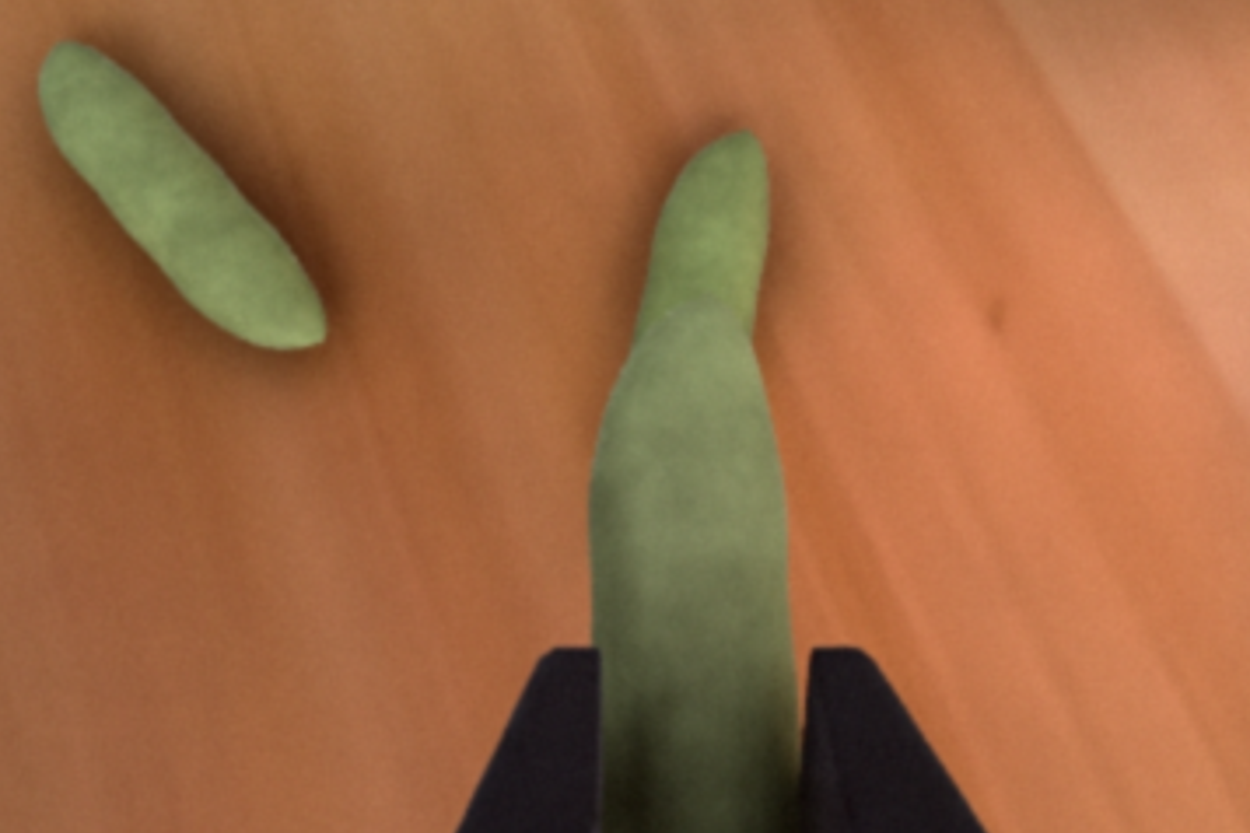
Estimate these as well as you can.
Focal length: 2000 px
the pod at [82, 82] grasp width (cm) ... 1.2
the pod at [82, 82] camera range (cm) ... 23.4
